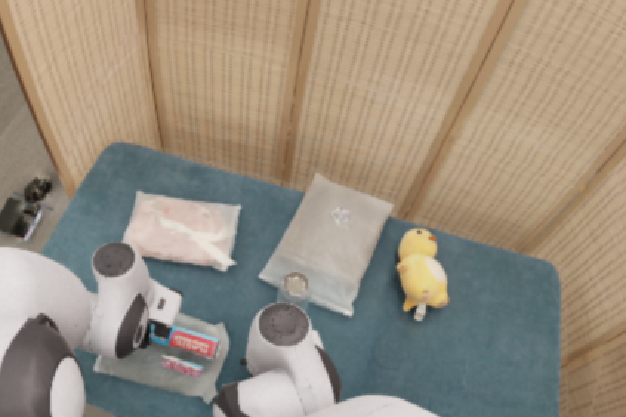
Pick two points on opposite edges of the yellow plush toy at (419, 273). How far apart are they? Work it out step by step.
Actual size ≈ 10.8 cm
Edges: (399, 277), (443, 270)
Apparent size = √((443 - 399)² + (277 - 270)²) = 45 px
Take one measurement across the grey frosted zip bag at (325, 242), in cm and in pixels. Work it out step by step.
Actual size ≈ 22.0 cm
Edges: (288, 227), (369, 260)
Apparent size = √((369 - 288)² + (260 - 227)²) = 87 px
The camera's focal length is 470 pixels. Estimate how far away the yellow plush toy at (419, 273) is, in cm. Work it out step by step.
Distance from the camera = focal length × actual size / apparent size = 470 × 10.8 / 45 = 112.8 cm
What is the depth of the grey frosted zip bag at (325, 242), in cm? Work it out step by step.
Distance from the camera = focal length × actual size / apparent size = 470 × 22.0 / 87 = 118.9 cm
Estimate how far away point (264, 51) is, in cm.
129.3
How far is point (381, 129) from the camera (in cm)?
145.8
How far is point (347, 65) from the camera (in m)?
1.287
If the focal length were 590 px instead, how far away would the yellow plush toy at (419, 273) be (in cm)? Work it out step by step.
Distance from the camera = focal length × actual size / apparent size = 590 × 10.8 / 45 = 141.6 cm
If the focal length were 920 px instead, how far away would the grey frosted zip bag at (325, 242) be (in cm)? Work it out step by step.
Distance from the camera = focal length × actual size / apparent size = 920 × 22.0 / 87 = 232.6 cm
